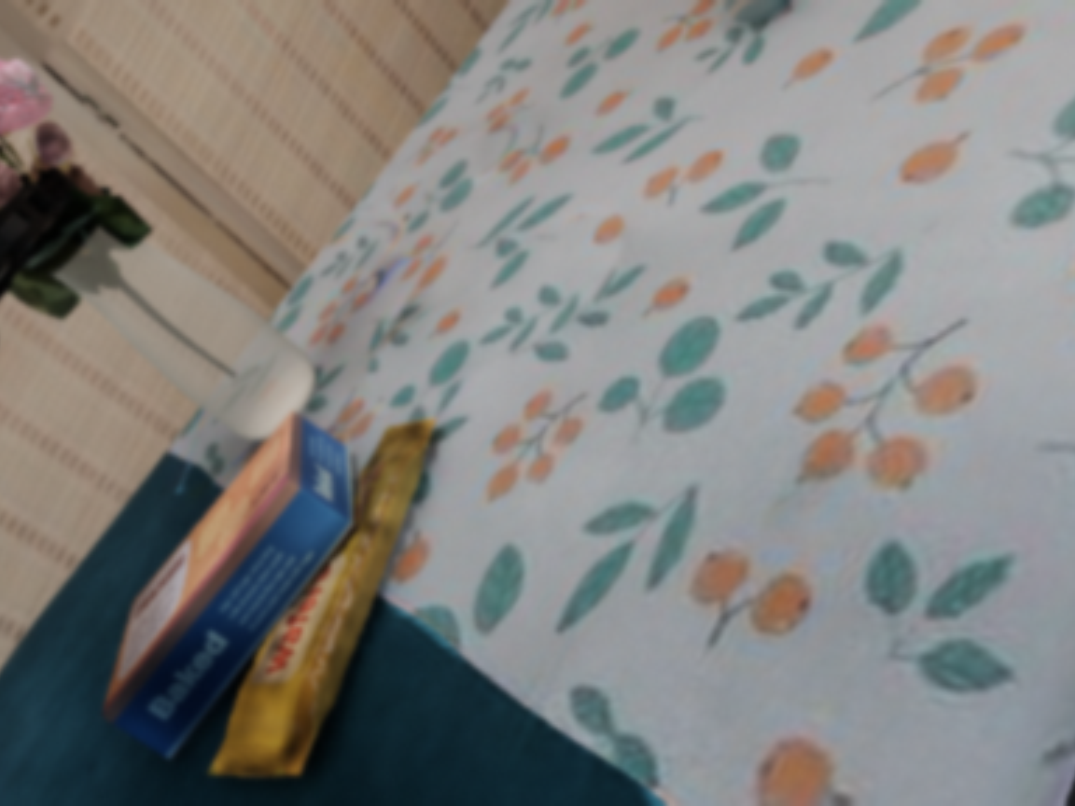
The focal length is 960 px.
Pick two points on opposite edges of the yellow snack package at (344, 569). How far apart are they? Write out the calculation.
True span ≈ 21.5 cm
Edges: (250, 774), (414, 420)
Apparent span = √((414 - 250)² + (774 - 420)²) = 390 px
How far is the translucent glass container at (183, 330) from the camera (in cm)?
67.8
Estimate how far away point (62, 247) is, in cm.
63.4
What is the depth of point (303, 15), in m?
1.04
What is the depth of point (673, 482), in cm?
40.9
